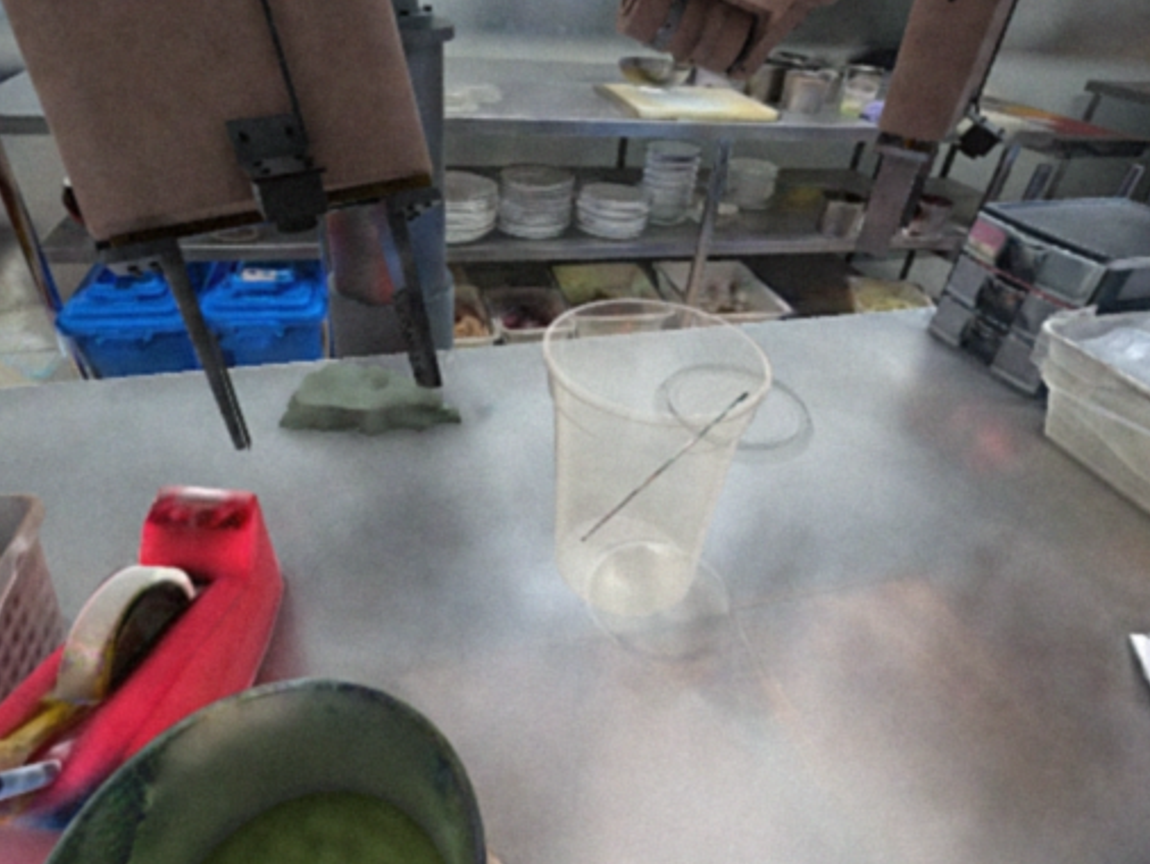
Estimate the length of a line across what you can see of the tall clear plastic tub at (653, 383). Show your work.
Actual size ≈ 21.1 cm
Edges: (566, 584), (680, 305)
Size in the image = √((680 − 566)² + (584 − 305)²) = 301 px
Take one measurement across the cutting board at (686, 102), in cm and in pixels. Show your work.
Actual size ≈ 45.1 cm
Edges: (604, 100), (767, 105)
Size in the image = √((767 − 604)² + (105 − 100)²) = 163 px
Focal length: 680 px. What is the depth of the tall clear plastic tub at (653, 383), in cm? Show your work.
Distance from the camera = focal length × actual size / size in the image = 680 × 21.1 / 301 = 47.7 cm
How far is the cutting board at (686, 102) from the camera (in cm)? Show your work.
Distance from the camera = focal length × actual size / size in the image = 680 × 45.1 / 163 = 188.1 cm
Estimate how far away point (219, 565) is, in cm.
40.0
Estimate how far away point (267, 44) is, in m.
0.28
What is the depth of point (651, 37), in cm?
62.5
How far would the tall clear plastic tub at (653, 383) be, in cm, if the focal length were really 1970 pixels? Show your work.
Distance from the camera = focal length × actual size / size in the image = 1970 × 21.1 / 301 = 138.1 cm
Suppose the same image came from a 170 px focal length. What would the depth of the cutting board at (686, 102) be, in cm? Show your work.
Distance from the camera = focal length × actual size / size in the image = 170 × 45.1 / 163 = 47.0 cm
